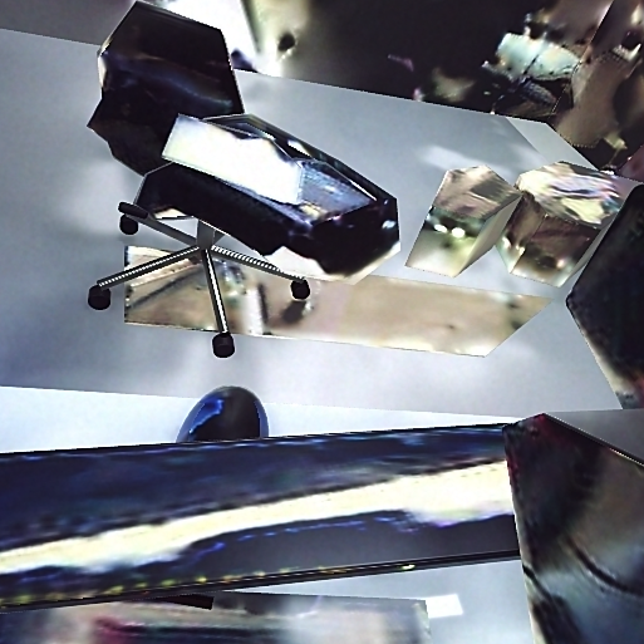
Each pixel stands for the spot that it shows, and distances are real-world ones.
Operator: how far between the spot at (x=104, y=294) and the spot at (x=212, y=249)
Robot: Estimated: 0.32 m.
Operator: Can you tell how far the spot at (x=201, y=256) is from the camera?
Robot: Approximately 1.47 m.
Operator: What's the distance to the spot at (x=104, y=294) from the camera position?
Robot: Depth: 1.36 m.
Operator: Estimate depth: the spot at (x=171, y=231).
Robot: 1.53 m from the camera.
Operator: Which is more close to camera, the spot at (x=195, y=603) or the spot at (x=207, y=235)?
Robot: Closer: the spot at (x=195, y=603)
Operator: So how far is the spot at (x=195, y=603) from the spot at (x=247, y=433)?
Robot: Close to 0.10 m.
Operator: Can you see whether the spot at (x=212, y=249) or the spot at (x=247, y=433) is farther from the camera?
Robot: the spot at (x=212, y=249)
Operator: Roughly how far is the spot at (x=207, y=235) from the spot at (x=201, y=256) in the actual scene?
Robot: I get 0.07 m.
